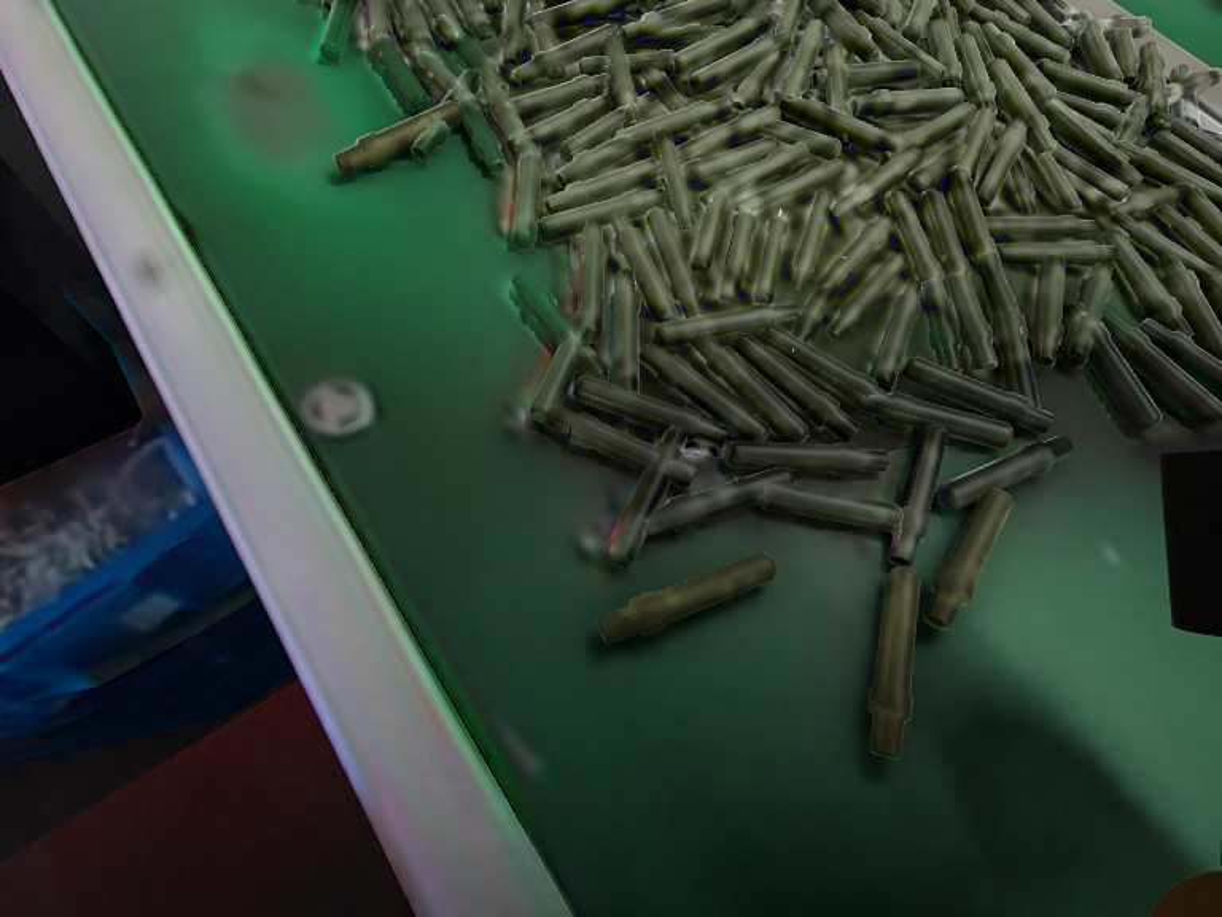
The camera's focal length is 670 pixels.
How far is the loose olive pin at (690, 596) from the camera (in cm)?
12.2
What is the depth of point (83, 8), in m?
0.180
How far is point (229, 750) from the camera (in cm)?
36.8
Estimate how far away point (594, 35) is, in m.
0.181
